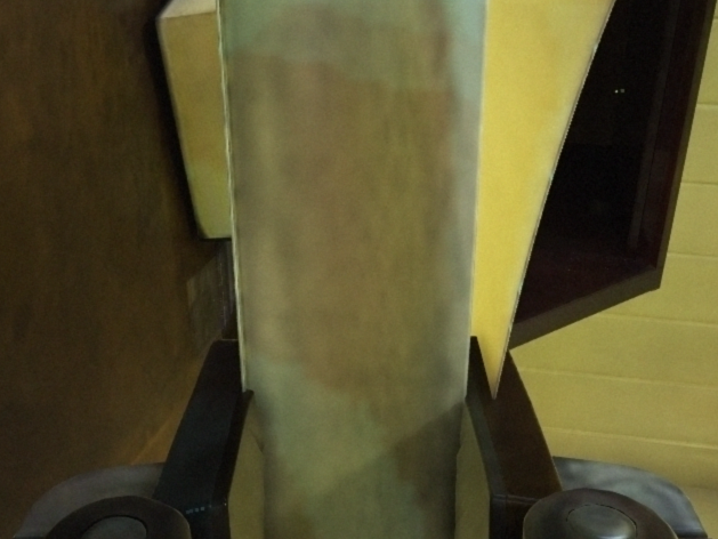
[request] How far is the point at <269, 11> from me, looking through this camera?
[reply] 7.8 cm
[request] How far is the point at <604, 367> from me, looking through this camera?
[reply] 102.1 cm
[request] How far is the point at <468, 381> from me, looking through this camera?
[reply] 9.6 cm
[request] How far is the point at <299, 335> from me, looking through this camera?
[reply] 9.0 cm
